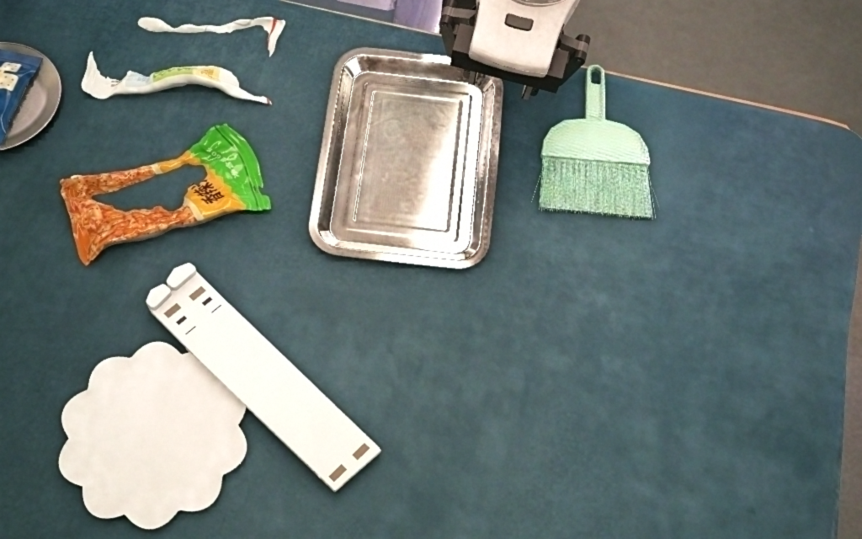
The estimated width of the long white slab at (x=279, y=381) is six centimetres.
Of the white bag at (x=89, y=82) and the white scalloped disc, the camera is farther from the white bag.
